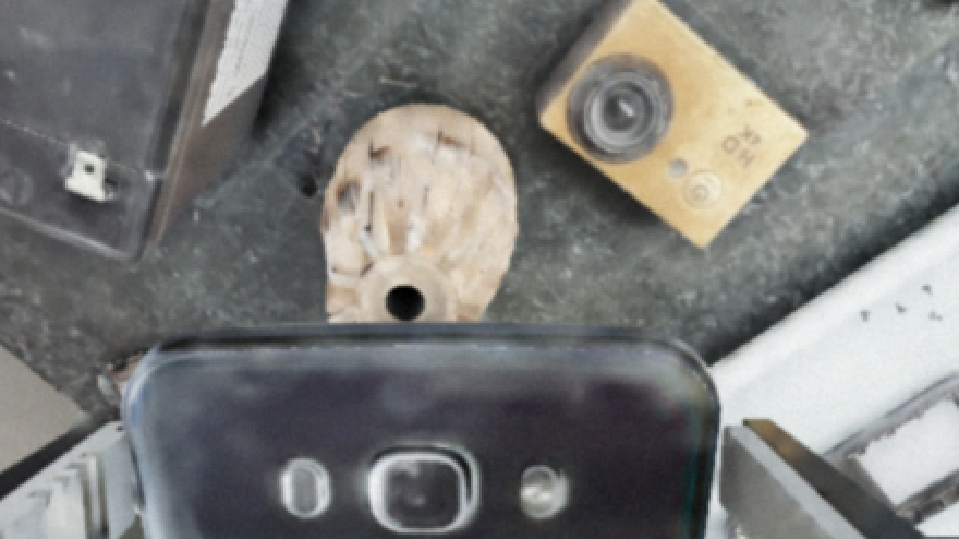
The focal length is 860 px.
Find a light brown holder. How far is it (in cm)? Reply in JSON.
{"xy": [439, 228], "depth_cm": 19.9}
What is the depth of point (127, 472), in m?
0.109
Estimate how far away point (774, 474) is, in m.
0.096
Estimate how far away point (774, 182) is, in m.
0.261
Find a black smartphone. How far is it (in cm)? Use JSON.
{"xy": [301, 498], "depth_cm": 11.0}
